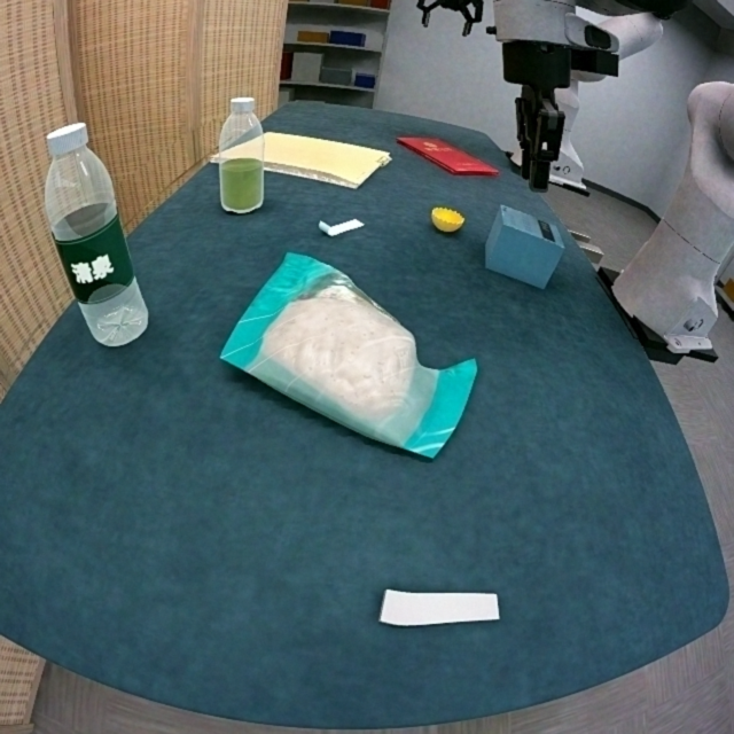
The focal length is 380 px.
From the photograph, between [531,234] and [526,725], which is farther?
[526,725]

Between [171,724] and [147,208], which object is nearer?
[171,724]

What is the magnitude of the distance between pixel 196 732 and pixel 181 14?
6.793 ft

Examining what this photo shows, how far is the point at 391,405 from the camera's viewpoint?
267 millimetres

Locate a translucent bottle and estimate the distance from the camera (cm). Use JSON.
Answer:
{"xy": [234, 153], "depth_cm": 40.1}

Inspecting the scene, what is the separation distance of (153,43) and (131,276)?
1.310 metres

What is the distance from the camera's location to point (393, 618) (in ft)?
0.621

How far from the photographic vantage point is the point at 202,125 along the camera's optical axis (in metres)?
1.147

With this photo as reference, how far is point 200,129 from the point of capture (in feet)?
3.754

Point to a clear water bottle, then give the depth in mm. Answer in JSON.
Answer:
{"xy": [70, 192], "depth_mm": 181}

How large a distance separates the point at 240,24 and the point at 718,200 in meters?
1.588

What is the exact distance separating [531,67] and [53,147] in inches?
16.33

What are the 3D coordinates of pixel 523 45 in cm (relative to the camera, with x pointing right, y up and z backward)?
(15.4, 31.5, -25.3)

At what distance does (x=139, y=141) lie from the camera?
1093 millimetres

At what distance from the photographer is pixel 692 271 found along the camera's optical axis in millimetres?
362

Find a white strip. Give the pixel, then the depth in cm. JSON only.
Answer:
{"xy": [469, 609], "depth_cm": 19.8}

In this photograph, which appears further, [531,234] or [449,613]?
[531,234]

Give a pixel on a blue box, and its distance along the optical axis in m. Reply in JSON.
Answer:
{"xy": [512, 247], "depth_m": 0.434}

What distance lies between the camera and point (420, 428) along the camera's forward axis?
10.83 inches

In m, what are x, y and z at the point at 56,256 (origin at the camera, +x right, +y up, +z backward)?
(-0.883, 0.315, -0.790)

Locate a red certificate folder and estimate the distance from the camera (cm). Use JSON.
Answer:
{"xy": [458, 162], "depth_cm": 75.8}

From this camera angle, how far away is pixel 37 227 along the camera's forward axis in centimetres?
68.3
